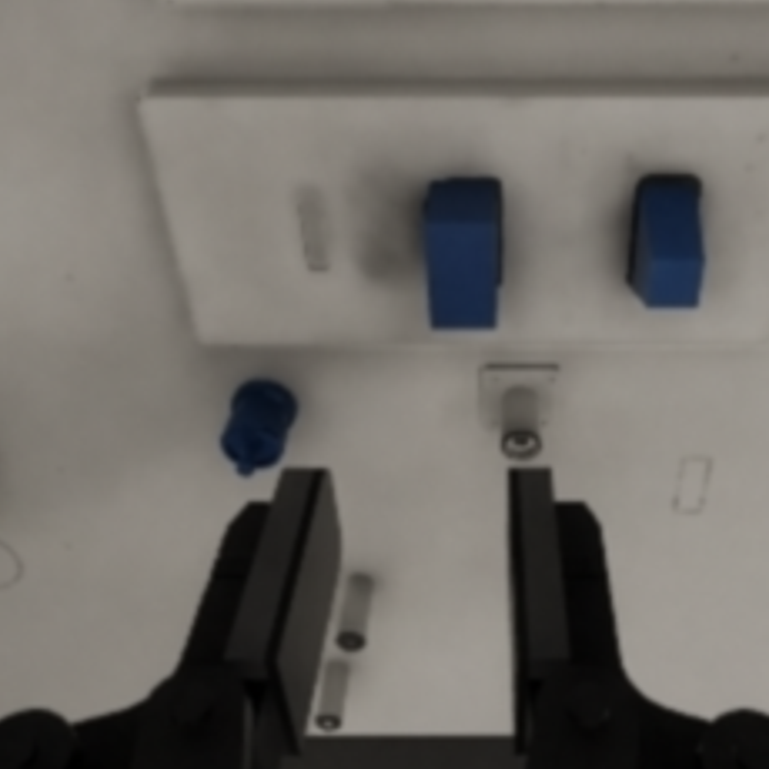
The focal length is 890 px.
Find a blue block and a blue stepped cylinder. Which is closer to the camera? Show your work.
Blue block: pixel (680, 255), depth ≈ 14.9 cm
Blue stepped cylinder: pixel (275, 409), depth ≈ 19.4 cm
Comparison: 14.9 < 19.4
Closer to the camera: blue block
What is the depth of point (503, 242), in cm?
16.6
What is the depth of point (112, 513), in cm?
22.3
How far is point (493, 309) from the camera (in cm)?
15.6
